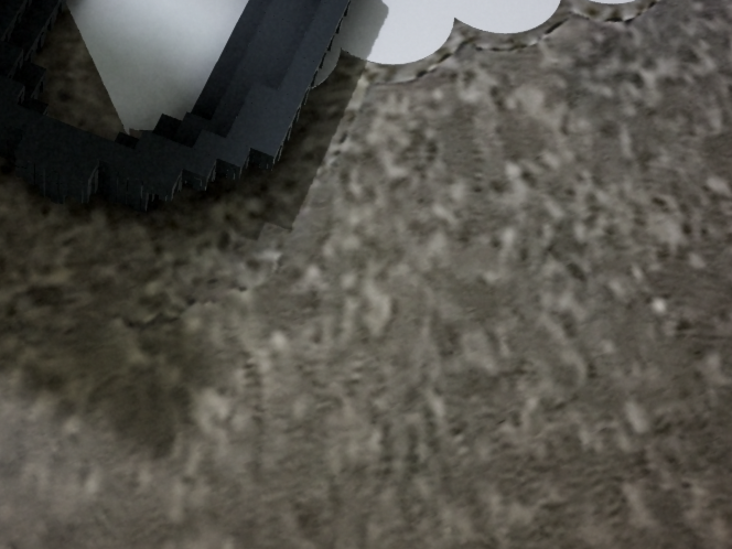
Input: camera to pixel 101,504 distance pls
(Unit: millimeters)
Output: Estimated at 437 mm.
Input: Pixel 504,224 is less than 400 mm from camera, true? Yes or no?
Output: no
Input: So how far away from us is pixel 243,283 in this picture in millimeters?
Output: It's roughly 474 mm from the lens.
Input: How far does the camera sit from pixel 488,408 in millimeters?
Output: Somewhere near 467 mm.
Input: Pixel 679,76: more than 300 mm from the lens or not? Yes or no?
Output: yes
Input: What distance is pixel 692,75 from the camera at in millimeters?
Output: Somewhere near 535 mm.
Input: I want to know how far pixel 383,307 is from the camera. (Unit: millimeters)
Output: I'd estimate 477 mm.
